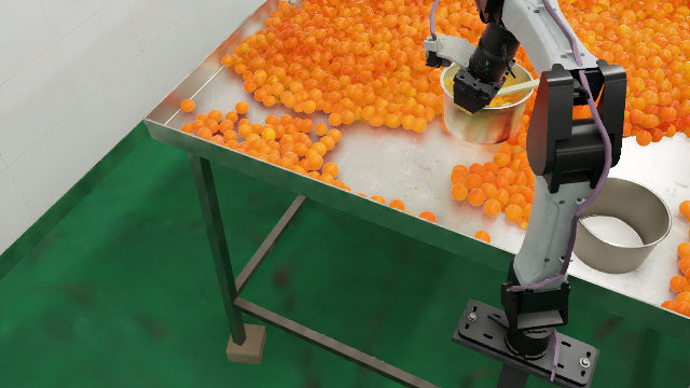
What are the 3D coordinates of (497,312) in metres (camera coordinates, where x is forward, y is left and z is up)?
(1.092, -0.241, -0.186)

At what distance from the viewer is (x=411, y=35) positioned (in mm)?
1518

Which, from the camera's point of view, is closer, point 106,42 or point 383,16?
point 383,16

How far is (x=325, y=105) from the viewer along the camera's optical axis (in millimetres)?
1415

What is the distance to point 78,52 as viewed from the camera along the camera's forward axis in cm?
220.1

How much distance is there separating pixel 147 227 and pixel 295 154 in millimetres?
1199

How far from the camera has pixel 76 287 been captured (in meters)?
2.186

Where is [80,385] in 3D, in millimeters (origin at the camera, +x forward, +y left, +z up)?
(1956, 748, -541)

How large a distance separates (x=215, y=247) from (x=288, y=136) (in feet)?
1.417

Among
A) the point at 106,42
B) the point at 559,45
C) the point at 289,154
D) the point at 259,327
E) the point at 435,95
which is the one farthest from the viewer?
the point at 106,42

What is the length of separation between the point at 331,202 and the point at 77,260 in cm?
133.7

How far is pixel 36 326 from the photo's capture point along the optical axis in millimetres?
2092

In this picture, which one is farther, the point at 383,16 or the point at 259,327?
the point at 259,327

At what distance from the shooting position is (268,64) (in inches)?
59.27

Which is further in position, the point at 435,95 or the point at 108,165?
the point at 108,165

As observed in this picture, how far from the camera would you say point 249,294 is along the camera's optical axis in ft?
7.068

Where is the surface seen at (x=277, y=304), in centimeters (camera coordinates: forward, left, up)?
(212.8, 20.7, -34.0)

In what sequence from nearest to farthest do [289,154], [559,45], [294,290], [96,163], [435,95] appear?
[559,45] → [289,154] → [435,95] → [294,290] → [96,163]

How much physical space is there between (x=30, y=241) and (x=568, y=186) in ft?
6.396

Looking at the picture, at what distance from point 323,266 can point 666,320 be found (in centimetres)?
129.5

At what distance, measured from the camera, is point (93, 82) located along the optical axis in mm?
2307

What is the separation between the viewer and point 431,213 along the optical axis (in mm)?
1211

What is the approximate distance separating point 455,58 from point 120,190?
1723mm
